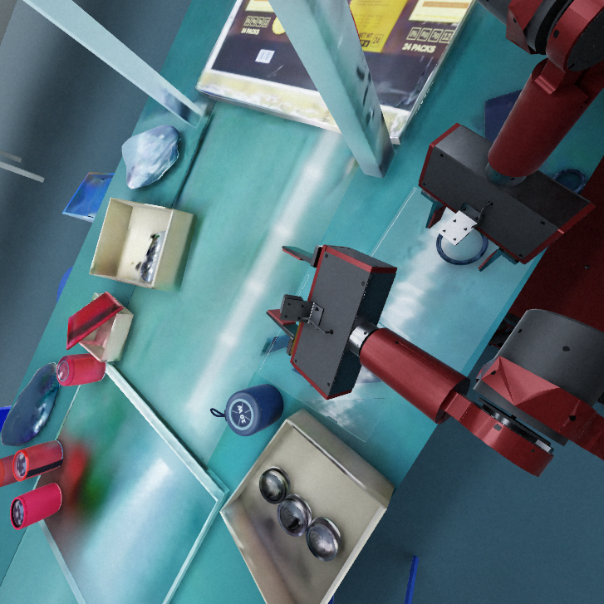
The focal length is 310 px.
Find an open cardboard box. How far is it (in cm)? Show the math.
Location: (149, 245)
Endpoints: (134, 284), (152, 205)
Apparent size = √((152 - 134)² + (284 - 205)²) = 81 px
Real size ≈ 21.2 cm
Distance = focal length × real size / apparent size = 310 × 21.2 / 81 = 81.1 cm
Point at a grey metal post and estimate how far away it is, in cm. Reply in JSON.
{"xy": [321, 31], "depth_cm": 28.3}
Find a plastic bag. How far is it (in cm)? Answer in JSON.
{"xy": [143, 170], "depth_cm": 81.1}
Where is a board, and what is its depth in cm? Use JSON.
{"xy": [116, 521], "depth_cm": 74.1}
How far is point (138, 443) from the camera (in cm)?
73.8
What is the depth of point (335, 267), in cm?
33.8
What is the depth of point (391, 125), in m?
0.54
